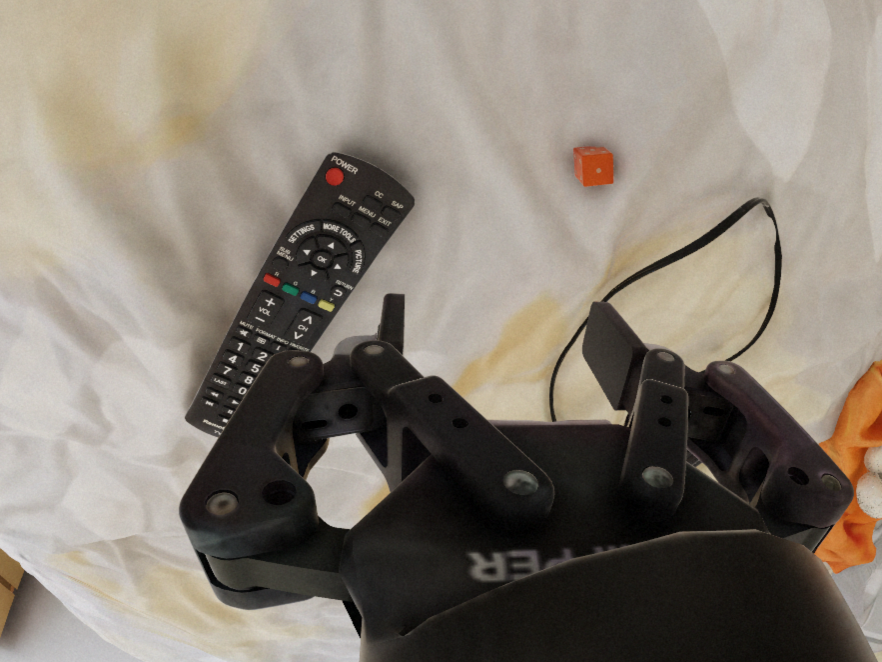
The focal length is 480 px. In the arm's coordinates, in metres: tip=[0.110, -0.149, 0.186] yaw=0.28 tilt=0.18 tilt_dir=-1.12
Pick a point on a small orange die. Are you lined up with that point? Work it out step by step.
Small orange die: at (599, 171)
Spot straight below the gripper: (465, 211)
Gap right in the picture ≈ 0.061 m
Gap up in the picture ≈ 0.035 m
Picture right, in the arm's axes = (cos(yaw), sin(yaw)) = (cos(0.28), sin(0.28)) = (0.961, 0.276)
Picture up, in the arm's axes = (-sin(yaw), cos(yaw)) = (-0.276, 0.961)
Move = gap right × picture right + gap up × picture up = 0.061 × (0.961, 0.276) + 0.035 × (-0.276, 0.961) = (0.049, 0.050) m
Target = tip + move = (0.110, -0.149) + (0.049, 0.050) = (0.159, -0.099) m
Length of the move = √(0.049² + 0.050²) = 0.070 m
Lined up (within 0.02 m)? 0.070 ≥ 0.02, so no
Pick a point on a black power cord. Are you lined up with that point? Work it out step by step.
Black power cord: at (672, 257)
Spot straight below the gripper: (465, 211)
Gap right in the picture ≈ 0.106 m
Gap up in the picture ≈ -0.003 m
Picture right, in the arm's axes = (cos(yaw), sin(yaw)) = (cos(0.28), sin(0.28)) = (0.961, 0.276)
Picture up, in the arm's axes = (-sin(yaw), cos(yaw)) = (-0.276, 0.961)
Move = gap right × picture right + gap up × picture up = 0.106 × (0.961, 0.276) + (-0.003) × (-0.276, 0.961) = (0.103, 0.026) m
Target = tip + move = (0.110, -0.149) + (0.103, 0.026) = (0.213, -0.123) m
Length of the move = √(0.103² + 0.026²) = 0.106 m
Lined up (within 0.02 m)? 0.106 ≥ 0.02, so no
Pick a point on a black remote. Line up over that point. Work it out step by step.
Black remote: at (286, 293)
Spot straight below the gripper: (465, 211)
Gap right in the picture ≈ -0.091 m
Gap up in the picture ≈ -0.030 m
Picture right, in the arm's axes = (cos(yaw), sin(yaw)) = (cos(0.28), sin(0.28)) = (0.961, 0.276)
Picture up, in the arm's axes = (-sin(yaw), cos(yaw)) = (-0.276, 0.961)
Move = gap right × picture right + gap up × picture up = -0.091 × (0.961, 0.276) + (-0.030) × (-0.276, 0.961) = (-0.079, -0.054) m
Target = tip + move = (0.110, -0.149) + (-0.079, -0.054) = (0.031, -0.203) m
Length of the move = √((-0.079)² + (-0.054)²) = 0.096 m
Lined up before moving (within 0.02 m)? 0.096 ≥ 0.02, so no
